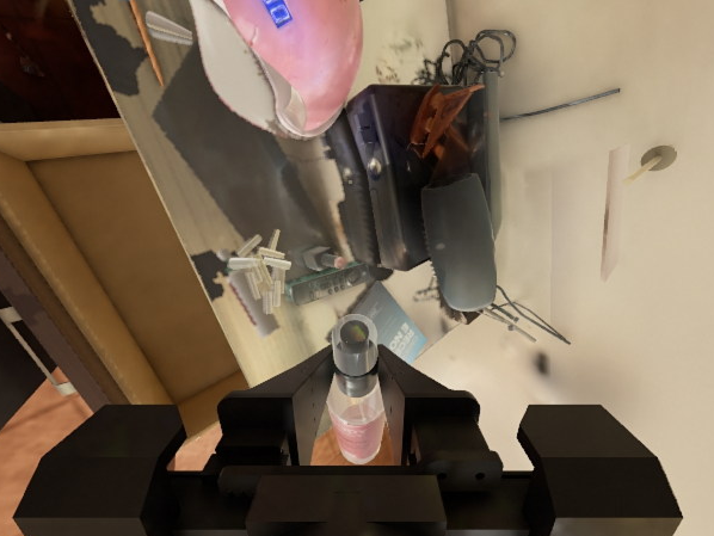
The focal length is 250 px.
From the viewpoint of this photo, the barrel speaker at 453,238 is 14.1 inches away.
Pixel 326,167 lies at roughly 15.8 inches from the camera.
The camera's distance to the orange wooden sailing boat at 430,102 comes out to 14.8 inches.
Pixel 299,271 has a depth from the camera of 15.7 inches.
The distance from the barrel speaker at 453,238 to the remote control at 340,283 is 7.5 inches.
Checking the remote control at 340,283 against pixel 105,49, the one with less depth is pixel 105,49.
